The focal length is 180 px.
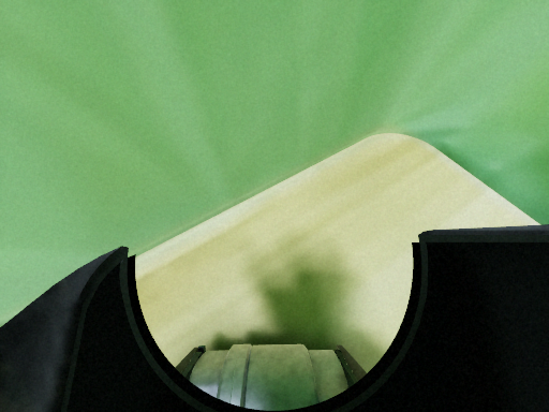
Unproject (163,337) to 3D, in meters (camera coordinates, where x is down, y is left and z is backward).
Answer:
(0.078, 0.066, -0.106)

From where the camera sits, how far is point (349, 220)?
0.14m

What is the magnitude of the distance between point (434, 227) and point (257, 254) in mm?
132

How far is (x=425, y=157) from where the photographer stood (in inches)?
6.43

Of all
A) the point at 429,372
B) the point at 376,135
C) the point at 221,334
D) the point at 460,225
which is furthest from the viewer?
the point at 376,135

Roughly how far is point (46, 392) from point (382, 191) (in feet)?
0.57

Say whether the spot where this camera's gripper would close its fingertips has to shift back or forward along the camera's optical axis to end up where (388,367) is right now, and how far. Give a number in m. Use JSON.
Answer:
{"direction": "back", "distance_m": 0.077}

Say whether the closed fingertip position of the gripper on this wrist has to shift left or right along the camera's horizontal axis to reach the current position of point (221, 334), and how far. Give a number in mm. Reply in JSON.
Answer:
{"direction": "left", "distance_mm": 28}

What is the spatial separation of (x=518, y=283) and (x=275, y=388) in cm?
8.3

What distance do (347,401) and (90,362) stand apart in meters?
0.02

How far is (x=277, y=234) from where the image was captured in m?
0.13

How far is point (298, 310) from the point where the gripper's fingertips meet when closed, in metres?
0.03

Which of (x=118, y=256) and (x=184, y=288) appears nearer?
(x=118, y=256)

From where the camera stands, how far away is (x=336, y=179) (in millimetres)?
154

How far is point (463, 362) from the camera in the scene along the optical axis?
0.01 metres

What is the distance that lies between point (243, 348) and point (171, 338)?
5.4 centimetres

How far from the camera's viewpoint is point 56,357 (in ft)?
0.04

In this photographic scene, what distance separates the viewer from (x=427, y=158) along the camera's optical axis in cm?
16.3

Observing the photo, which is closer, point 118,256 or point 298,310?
point 118,256

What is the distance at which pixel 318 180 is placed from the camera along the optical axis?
15.4cm

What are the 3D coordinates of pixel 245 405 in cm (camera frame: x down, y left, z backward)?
(7.0, 1.0, -6.3)

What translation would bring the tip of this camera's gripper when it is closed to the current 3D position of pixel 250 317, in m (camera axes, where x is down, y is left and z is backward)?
(-0.007, 0.012, -0.021)

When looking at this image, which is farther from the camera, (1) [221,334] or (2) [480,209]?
(2) [480,209]

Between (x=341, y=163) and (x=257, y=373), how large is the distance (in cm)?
15.4

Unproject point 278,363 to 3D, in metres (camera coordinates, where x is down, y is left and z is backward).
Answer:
(0.065, -0.002, -0.074)

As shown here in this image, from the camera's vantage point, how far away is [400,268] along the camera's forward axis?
0.12m

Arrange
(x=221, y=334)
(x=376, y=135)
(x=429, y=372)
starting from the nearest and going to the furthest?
(x=429, y=372) < (x=221, y=334) < (x=376, y=135)
